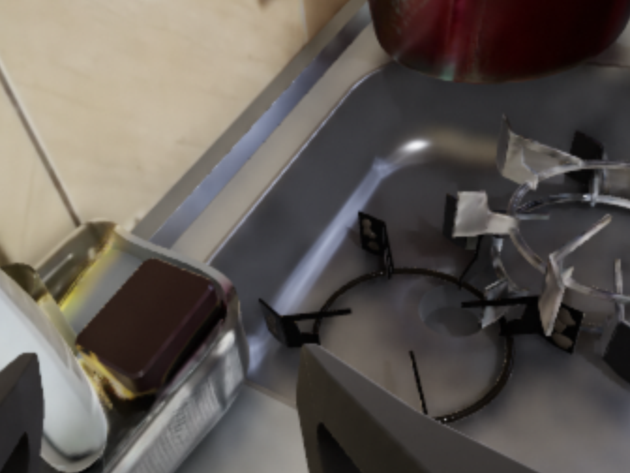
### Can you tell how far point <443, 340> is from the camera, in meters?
Approximately 0.533 meters.

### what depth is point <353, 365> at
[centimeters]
Approximately 51.7 centimeters.

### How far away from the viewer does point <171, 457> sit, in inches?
Approximately 13.4 inches.

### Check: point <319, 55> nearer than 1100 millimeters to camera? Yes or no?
Yes.

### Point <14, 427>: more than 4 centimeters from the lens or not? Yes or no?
Yes.

